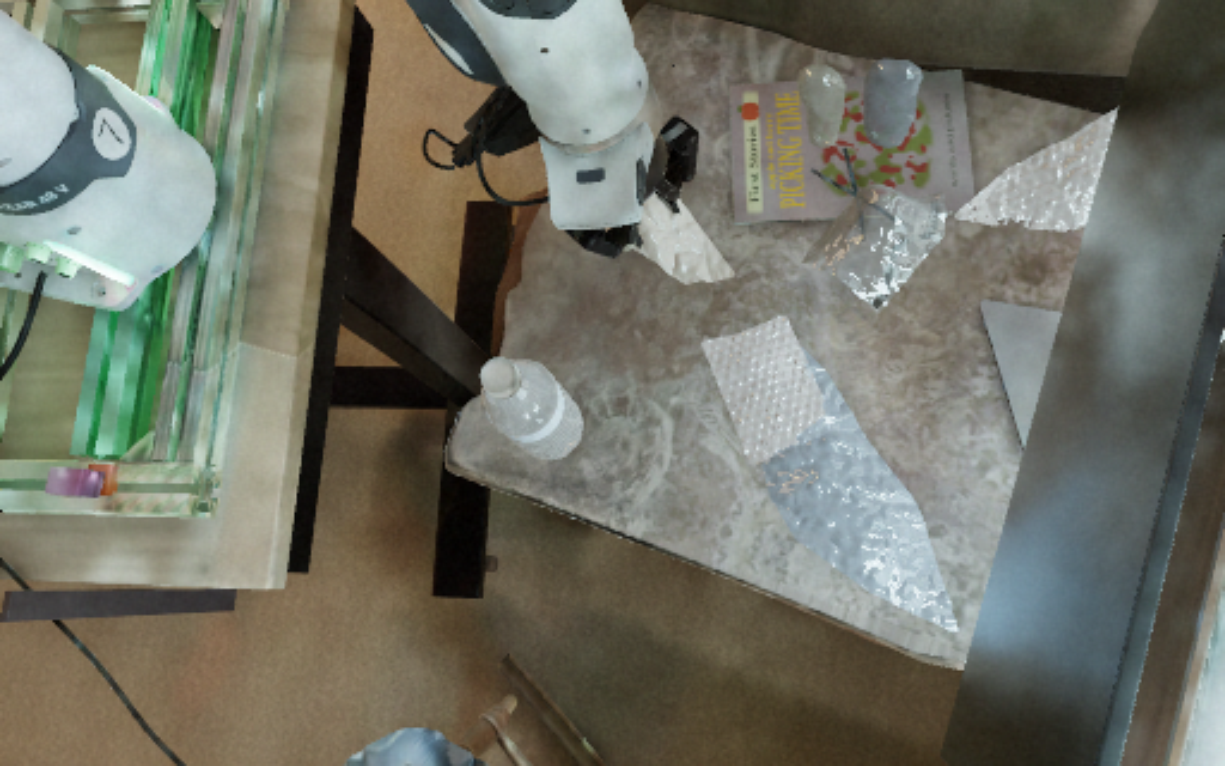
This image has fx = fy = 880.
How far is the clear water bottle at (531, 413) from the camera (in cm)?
71.4
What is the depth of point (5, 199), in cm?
59.6
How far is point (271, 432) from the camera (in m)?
0.728
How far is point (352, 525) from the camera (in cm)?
145.9
